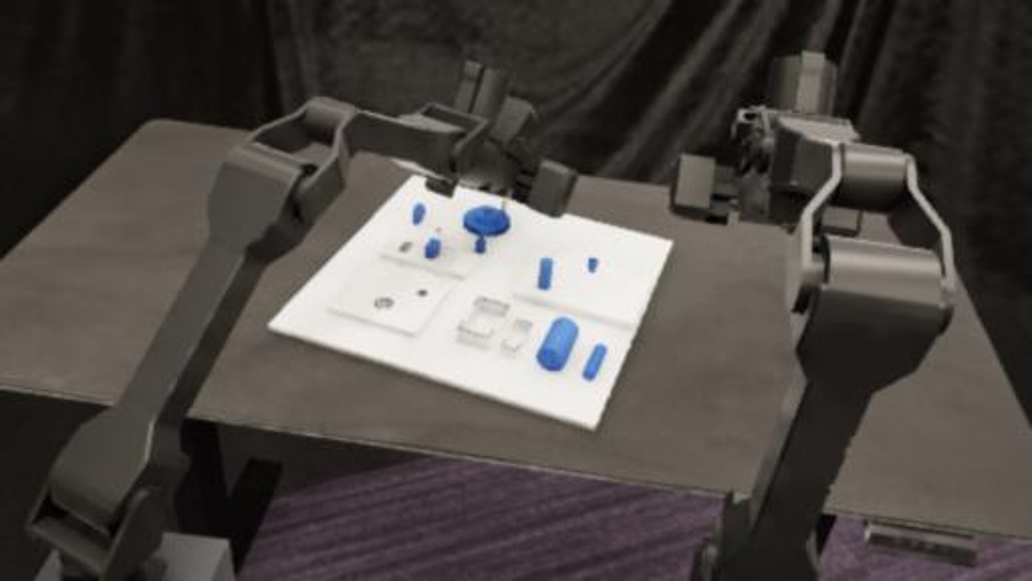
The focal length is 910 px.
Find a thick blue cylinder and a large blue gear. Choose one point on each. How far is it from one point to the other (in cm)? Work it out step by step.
Thick blue cylinder: pixel (567, 331), depth ~ 100.4 cm
Large blue gear: pixel (498, 226), depth ~ 120.6 cm
Gap across the image ~ 15.2 cm
Depth gap = 120.6 - 100.4 = 20.2 cm
Straight-line distance = sqrt(gap across the image**2 + depth gap**2) = sqrt(15.2**2 + 20.2**2) = 25.3 cm
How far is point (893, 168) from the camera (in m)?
0.539
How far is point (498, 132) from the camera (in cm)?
106.6
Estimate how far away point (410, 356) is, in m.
0.998
